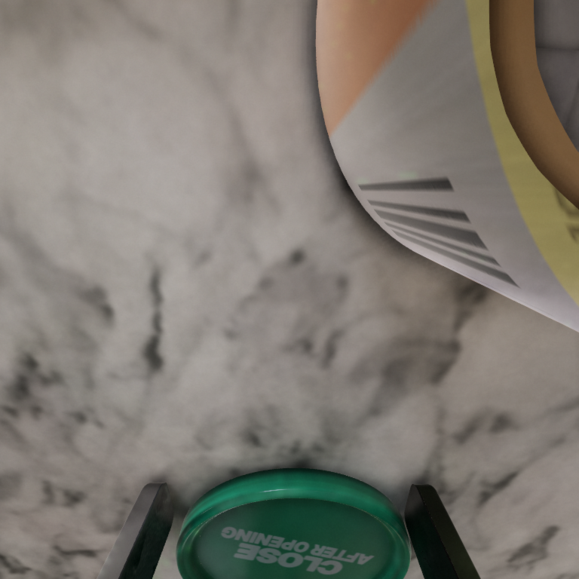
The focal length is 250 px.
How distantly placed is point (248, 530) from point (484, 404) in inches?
3.56

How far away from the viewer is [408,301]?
63 millimetres

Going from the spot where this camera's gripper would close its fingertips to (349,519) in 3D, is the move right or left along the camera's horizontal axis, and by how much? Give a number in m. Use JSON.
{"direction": "right", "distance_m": 0.021}

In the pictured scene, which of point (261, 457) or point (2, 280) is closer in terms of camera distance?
point (2, 280)

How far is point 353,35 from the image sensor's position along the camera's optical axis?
0.02 metres

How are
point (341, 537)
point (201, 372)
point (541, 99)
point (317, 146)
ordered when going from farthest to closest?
point (341, 537), point (201, 372), point (317, 146), point (541, 99)

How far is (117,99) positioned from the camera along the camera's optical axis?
48 mm

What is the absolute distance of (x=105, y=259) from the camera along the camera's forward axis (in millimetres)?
59

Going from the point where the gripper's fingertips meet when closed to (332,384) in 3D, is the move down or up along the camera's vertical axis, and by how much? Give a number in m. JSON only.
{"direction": "up", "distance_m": 0.043}

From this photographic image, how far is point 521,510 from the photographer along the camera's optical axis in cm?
9.4

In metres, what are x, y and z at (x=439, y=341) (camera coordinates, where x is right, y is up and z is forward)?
(0.040, -0.014, 0.067)

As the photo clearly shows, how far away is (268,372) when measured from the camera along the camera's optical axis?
2.79 inches

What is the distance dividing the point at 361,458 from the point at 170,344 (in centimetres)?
7.1

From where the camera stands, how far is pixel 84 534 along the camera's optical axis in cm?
9.9

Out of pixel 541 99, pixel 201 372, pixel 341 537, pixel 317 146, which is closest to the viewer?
pixel 541 99

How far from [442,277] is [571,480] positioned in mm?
97

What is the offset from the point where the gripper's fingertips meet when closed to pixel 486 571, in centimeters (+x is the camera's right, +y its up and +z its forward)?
(8.5, -5.2, 0.7)

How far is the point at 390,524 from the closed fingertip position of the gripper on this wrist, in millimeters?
39

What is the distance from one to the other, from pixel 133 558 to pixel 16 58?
0.12 m

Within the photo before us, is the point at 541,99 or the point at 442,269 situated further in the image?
the point at 442,269

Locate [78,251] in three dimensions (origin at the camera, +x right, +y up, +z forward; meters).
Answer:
(-0.048, 0.009, 0.058)

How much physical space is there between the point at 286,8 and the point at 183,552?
0.15 meters

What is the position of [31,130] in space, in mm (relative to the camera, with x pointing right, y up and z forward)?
(-50, 31, 49)

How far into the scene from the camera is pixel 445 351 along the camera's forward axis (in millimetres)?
69

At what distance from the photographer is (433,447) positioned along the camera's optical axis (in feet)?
0.27

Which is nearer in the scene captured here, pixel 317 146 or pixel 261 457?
pixel 317 146

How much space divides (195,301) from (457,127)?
2.34 inches
